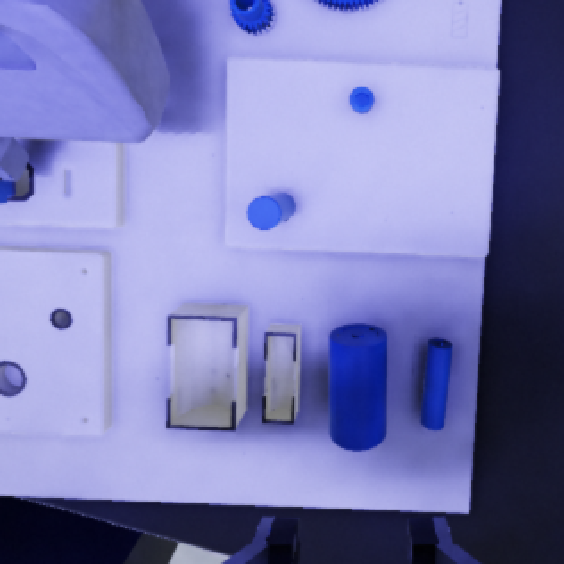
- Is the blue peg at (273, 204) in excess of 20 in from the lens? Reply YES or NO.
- NO
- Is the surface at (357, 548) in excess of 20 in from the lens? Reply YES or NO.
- NO
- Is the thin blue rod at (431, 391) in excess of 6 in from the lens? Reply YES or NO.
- YES
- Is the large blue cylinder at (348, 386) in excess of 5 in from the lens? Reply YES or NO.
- YES
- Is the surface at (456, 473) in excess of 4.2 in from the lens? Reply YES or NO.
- YES
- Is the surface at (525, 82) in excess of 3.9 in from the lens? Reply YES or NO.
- YES
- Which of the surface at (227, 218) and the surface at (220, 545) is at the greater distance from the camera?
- the surface at (220, 545)
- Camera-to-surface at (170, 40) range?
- ~8.8 in
